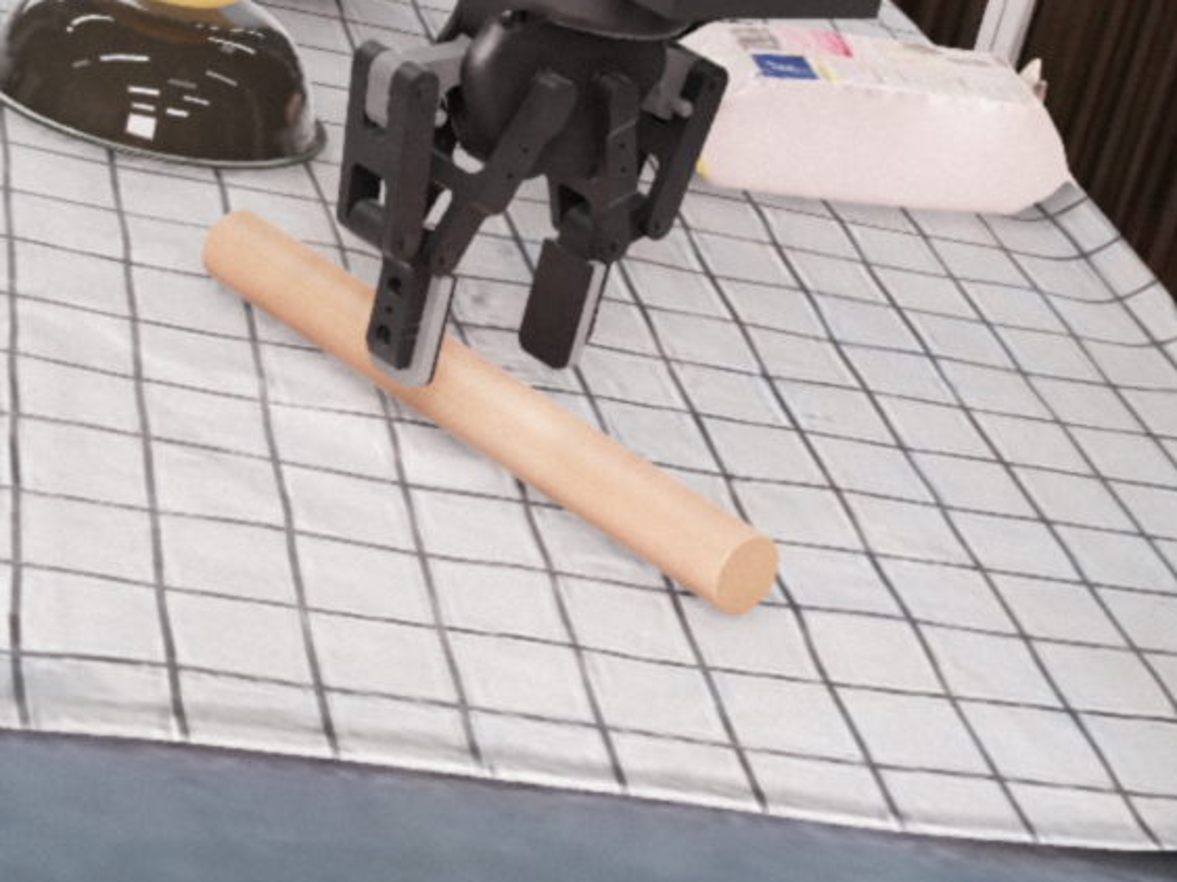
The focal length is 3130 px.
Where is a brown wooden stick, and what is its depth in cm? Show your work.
Position in the image: (235, 241)
Edges: (467, 444), (512, 375)
Size in pixels = sqrt((512 - 467)^2 + (444 - 375)^2) = 82 px
True size ≈ 2.6 cm
Distance from the camera = focal length * true size / size in pixels = 3130 * 2.6 / 82 = 99.2 cm
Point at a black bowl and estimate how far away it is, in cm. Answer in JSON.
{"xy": [254, 107], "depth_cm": 114.6}
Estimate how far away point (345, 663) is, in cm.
82.6
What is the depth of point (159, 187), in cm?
111.1
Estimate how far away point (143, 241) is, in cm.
105.7
